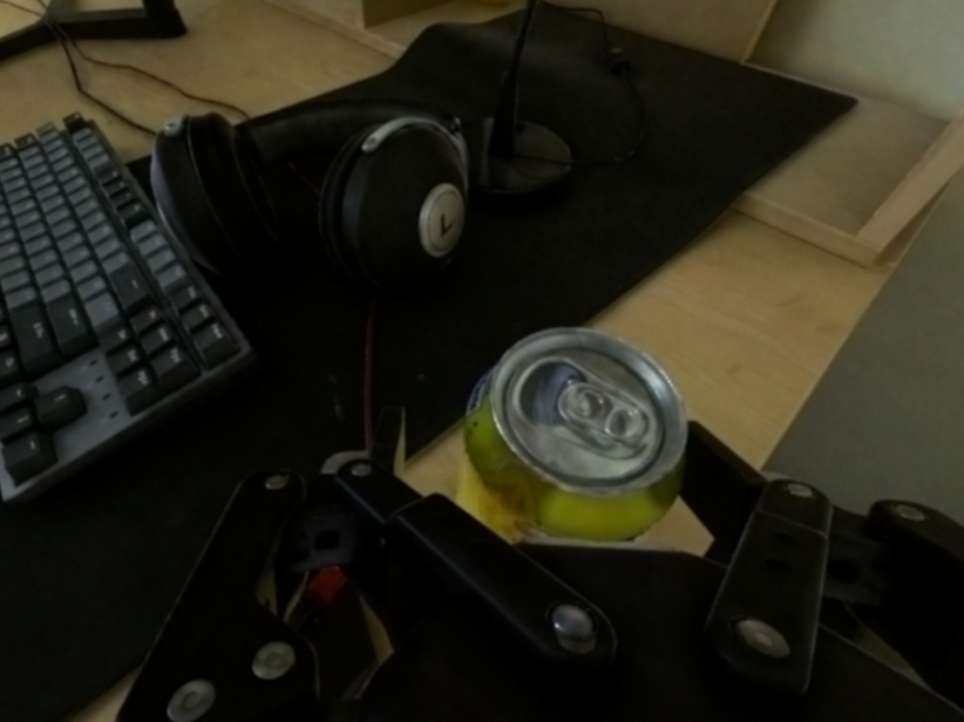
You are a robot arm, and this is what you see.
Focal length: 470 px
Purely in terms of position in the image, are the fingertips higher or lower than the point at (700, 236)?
lower
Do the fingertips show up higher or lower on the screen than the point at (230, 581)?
higher
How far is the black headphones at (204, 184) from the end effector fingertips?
22 cm
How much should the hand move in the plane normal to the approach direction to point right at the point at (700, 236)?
17 cm to the right, 5 cm up
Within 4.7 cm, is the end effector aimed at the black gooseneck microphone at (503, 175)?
no
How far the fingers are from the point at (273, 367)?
18 cm
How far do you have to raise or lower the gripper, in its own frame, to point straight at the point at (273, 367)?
2 cm down
